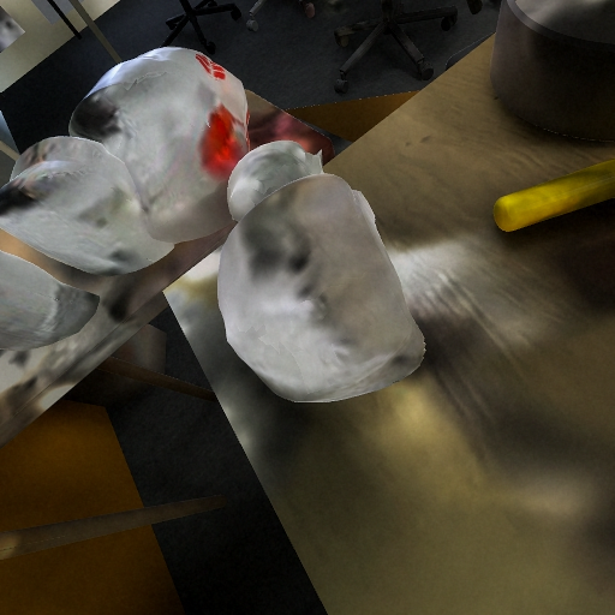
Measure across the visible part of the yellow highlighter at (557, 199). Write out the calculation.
Real span ~ 1.7 cm
Endpoints: (551, 180), (563, 214)
Span in pixels = sqrt((563 - 551)**2 + (214 - 180)**2) = 36 px
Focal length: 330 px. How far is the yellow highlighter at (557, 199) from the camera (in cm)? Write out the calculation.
Distance = focal length * real span / span in pixels = 330 * 1.7 / 36 = 15.6 cm
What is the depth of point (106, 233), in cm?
28.6
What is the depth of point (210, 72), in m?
0.300
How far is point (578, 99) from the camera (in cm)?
16.9
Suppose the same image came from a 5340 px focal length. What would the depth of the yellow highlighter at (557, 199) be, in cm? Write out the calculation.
Distance = focal length * real span / span in pixels = 5340 * 1.7 / 36 = 252.2 cm
